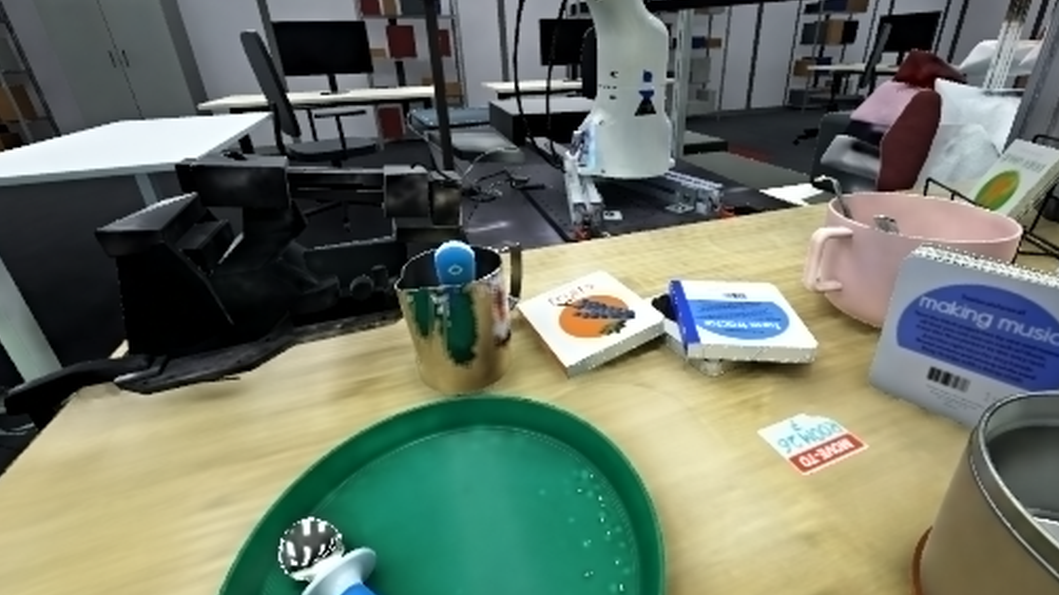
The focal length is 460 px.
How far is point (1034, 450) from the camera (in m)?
0.19
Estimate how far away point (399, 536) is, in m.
0.23
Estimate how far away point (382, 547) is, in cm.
22.0
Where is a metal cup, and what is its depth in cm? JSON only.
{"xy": [458, 363], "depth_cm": 31.2}
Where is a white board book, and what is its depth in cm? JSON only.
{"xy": [602, 330], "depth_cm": 36.0}
